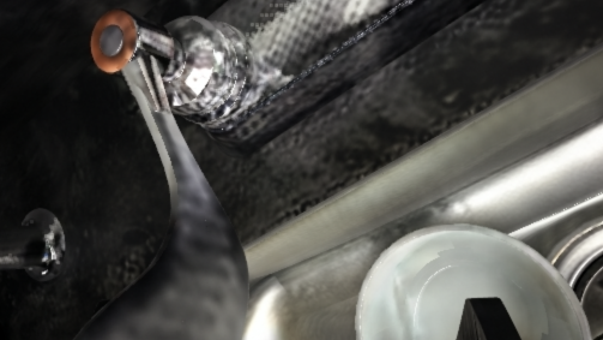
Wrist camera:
Weighing the spot at pixel x=341, y=36 against the spot at pixel x=78, y=35 for camera distance, the nearer is the spot at pixel x=341, y=36.
The spot at pixel x=241, y=215 appears at a camera distance of 18.8 cm.
Of the spot at pixel x=17, y=254 and the spot at pixel x=487, y=67, the one sitting further away is the spot at pixel x=17, y=254.
Weighing the spot at pixel x=362, y=53 against the spot at pixel x=343, y=212 for camera distance, the nearer is the spot at pixel x=362, y=53.
The Euclidean distance from the spot at pixel x=241, y=215 to the spot at pixel x=341, y=36 measures 8.2 cm.
